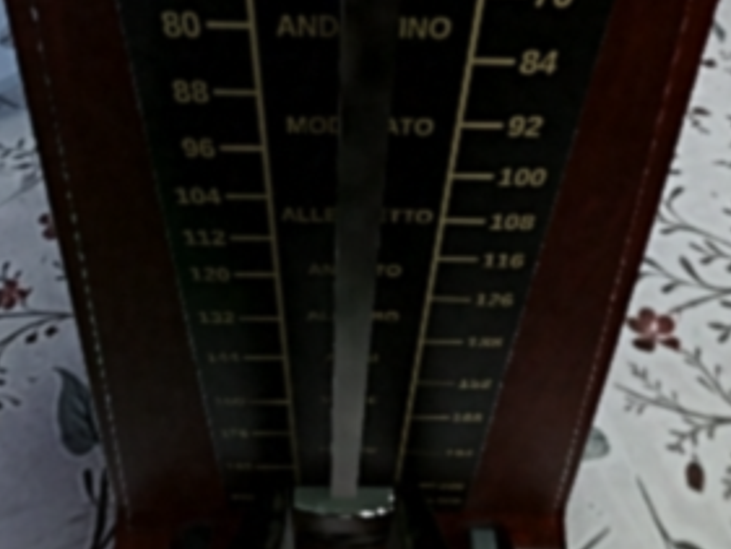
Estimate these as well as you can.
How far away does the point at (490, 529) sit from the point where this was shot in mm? 112
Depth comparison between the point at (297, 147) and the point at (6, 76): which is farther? point at (6, 76)
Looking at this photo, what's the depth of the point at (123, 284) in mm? 60
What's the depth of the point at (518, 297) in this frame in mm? 61
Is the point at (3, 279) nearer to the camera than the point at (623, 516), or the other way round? point at (623, 516)
